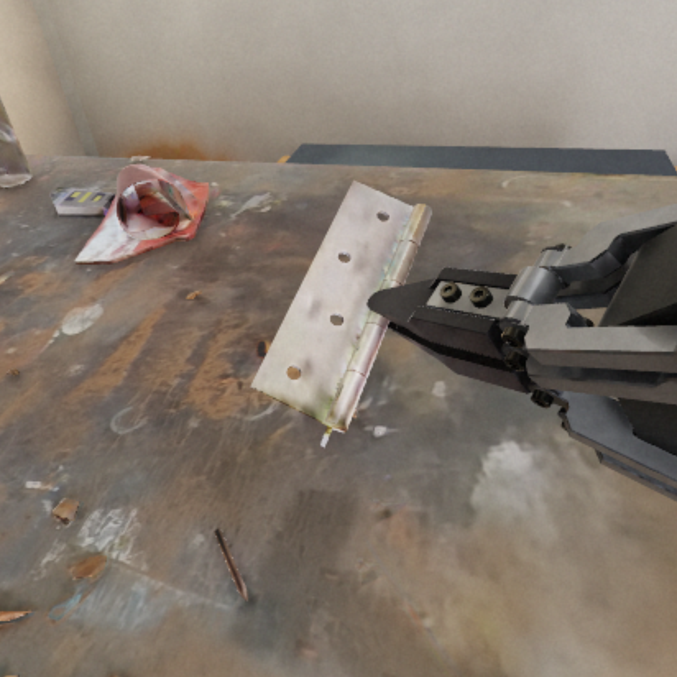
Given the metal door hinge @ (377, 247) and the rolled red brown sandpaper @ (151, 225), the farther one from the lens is the rolled red brown sandpaper.
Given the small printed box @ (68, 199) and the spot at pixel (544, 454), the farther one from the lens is the small printed box @ (68, 199).
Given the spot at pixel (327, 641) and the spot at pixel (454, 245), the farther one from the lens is the spot at pixel (454, 245).
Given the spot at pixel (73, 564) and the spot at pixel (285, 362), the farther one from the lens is the spot at pixel (73, 564).
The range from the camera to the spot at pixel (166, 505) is 0.315 m.
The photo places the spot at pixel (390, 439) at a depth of 0.350 m.
